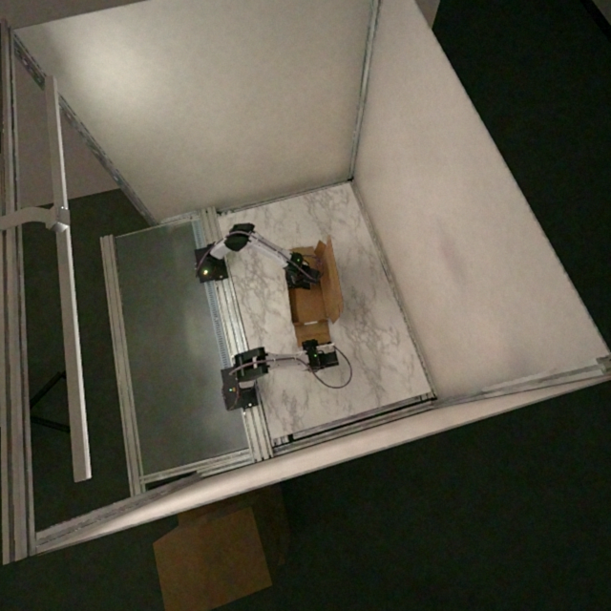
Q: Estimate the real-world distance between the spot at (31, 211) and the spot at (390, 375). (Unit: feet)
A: About 4.5 feet apart.
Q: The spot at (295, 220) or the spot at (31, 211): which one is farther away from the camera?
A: The spot at (295, 220) is further.
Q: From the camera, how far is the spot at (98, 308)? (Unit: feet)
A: Estimated at 8.5 feet.
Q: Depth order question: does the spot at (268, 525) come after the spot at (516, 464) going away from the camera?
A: nope
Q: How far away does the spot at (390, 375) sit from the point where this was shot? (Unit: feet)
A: 5.3 feet.
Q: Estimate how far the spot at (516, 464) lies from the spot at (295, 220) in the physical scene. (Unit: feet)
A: I get 6.3 feet.
